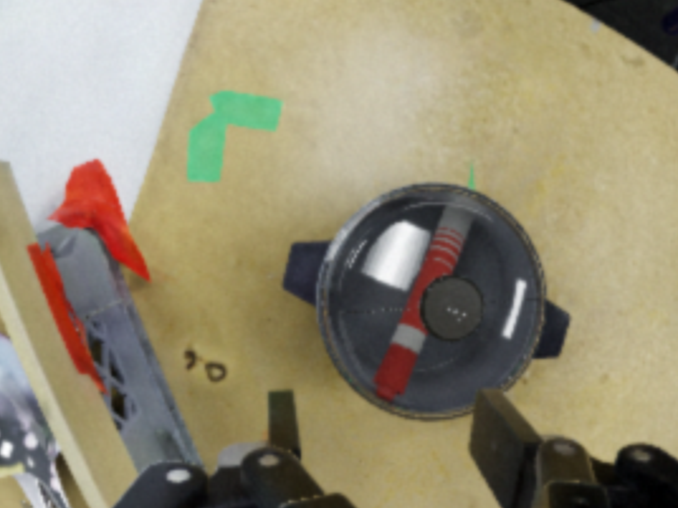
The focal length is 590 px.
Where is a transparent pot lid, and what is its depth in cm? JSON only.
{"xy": [428, 309], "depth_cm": 26.6}
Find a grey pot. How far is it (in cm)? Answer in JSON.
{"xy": [302, 266], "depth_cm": 30.4}
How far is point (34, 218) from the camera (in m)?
0.36
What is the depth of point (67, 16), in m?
0.33
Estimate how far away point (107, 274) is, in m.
0.34
